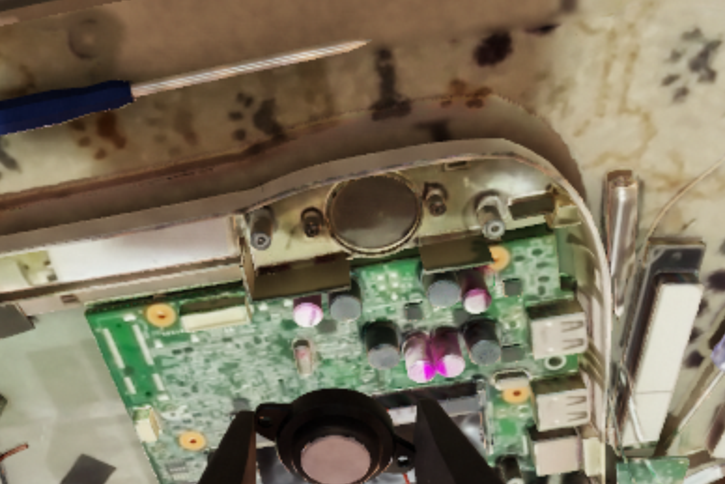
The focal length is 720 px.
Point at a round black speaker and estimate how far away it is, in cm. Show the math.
Position in the image: (303, 438)
Opposite edges: (276, 452), (394, 424)
Apparent size = sqrt((394 - 276)^2 + (452 - 424)^2) = 121 px
Actual size ≈ 2.3 cm
Distance = focal length * actual size / apparent size = 720 * 2.3 / 121 = 13.7 cm
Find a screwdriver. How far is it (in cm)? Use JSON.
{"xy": [10, 116], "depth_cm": 16.2}
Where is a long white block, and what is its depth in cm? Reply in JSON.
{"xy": [675, 284], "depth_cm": 18.4}
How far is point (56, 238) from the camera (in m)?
0.17
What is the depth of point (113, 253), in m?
0.17
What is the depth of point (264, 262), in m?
0.18
